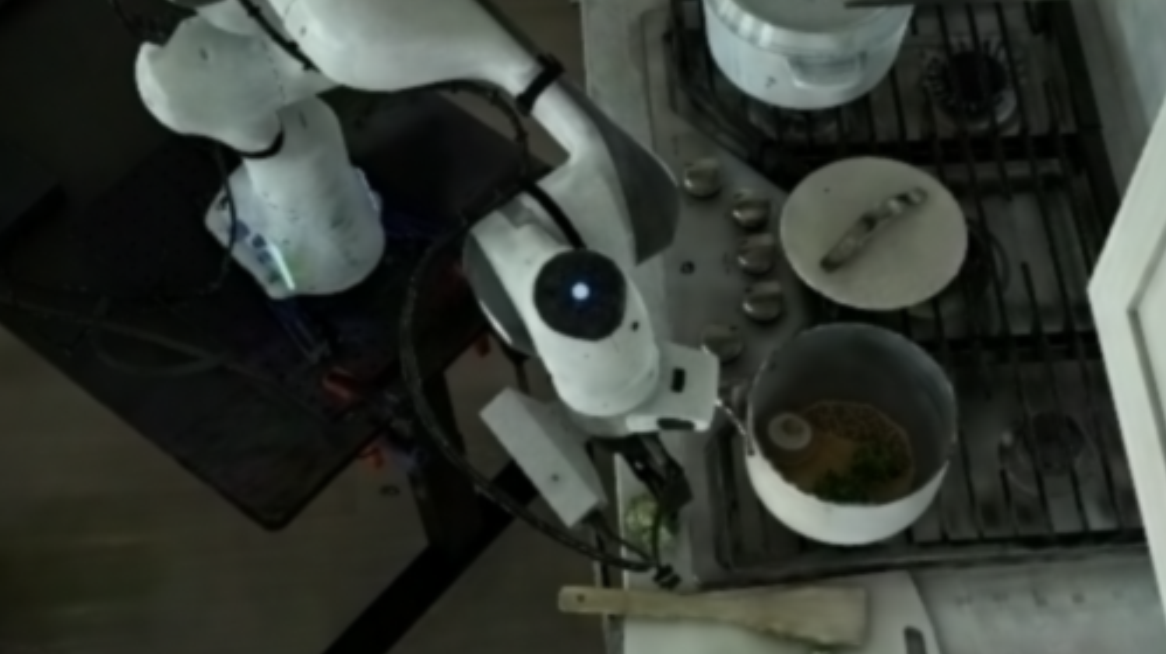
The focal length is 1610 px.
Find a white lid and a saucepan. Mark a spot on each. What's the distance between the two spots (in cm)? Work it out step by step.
White lid: at (875, 232), depth ≈ 173.2 cm
Saucepan: at (830, 367), depth ≈ 161.9 cm
Difference in the image plane ≈ 16.5 cm
Depth difference = 173.2 − 161.9 = 11.3 cm
Total distance = √(difference in the image plane² + depth difference²) = √(16.5² + 11.3²) = 20.0 cm
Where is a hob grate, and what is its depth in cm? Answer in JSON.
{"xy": [744, 122], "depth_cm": 181.3}
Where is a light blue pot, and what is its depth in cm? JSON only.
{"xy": [807, 92], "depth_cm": 177.6}
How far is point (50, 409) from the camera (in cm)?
274.4
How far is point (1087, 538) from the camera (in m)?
1.584
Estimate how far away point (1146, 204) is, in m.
1.001
